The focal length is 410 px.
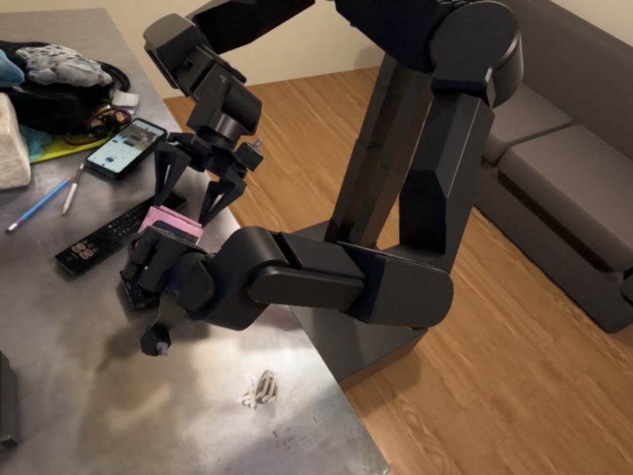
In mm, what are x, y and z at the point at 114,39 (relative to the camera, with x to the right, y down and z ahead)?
(-551, -540, 1128)

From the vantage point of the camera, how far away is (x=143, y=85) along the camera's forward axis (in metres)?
1.020

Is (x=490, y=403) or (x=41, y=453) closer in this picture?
(x=41, y=453)

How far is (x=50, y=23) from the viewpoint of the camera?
3.680 feet

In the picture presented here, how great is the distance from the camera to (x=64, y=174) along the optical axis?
2.602 feet

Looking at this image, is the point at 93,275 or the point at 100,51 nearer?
the point at 93,275

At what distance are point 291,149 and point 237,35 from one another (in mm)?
1596

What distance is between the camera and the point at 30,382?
0.554m

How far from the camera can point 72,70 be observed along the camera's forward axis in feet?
2.678

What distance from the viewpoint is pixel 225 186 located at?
1.972ft

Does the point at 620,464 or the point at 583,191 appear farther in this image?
the point at 583,191

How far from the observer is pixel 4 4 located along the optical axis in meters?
1.783

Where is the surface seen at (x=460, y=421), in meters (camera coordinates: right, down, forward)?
(0.546, 0.697, 1.567)

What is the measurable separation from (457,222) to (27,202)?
28.87 inches

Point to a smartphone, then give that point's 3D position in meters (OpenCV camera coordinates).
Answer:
(116, 155), at (-0.400, -0.164, 0.826)

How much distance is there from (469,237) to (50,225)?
1973 mm

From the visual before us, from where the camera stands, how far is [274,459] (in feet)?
1.799

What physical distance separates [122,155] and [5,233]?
0.247 meters
